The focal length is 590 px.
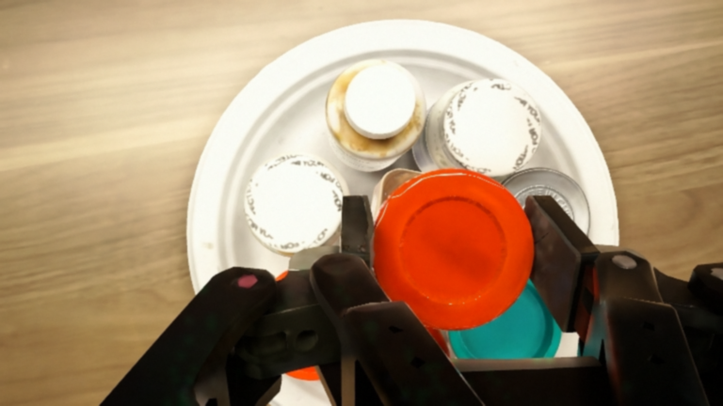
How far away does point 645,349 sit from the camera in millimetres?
92

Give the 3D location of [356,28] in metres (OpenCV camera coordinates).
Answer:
(-0.003, -0.088, 0.296)

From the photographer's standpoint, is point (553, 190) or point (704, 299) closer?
point (704, 299)

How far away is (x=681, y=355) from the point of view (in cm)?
9.0

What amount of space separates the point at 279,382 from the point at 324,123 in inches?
8.12

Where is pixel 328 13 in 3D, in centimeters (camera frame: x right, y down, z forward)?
(-1.8, -10.3, 31.8)

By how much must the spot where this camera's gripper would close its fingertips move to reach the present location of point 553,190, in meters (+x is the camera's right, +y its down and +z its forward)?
(0.059, -0.011, 0.081)

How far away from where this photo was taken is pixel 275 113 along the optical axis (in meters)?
0.299

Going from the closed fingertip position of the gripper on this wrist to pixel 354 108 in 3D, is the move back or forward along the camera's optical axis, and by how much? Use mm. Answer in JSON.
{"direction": "forward", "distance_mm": 47}

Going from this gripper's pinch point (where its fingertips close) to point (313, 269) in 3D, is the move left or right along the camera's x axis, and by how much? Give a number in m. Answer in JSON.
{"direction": "left", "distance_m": 0.034}

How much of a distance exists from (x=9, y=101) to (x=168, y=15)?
0.096 metres

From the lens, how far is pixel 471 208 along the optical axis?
157 millimetres

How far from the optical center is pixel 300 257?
137 mm

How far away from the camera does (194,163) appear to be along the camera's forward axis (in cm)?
31.3

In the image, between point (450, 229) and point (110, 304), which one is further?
point (110, 304)

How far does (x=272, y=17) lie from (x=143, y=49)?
0.071 m

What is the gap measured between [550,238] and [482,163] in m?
0.087

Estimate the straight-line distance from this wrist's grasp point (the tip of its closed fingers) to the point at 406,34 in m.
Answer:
0.154

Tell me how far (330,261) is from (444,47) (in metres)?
0.202

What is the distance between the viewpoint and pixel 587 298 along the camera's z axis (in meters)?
0.136

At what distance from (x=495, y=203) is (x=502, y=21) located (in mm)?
197

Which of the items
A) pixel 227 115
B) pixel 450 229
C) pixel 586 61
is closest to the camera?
pixel 450 229

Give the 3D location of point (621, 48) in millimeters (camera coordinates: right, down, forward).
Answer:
(143, -85, 322)

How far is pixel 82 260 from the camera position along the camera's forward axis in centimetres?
31.0

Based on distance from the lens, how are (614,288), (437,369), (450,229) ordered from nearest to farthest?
(437,369)
(614,288)
(450,229)

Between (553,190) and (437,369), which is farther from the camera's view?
(553,190)

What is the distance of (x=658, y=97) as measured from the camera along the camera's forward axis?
322 millimetres
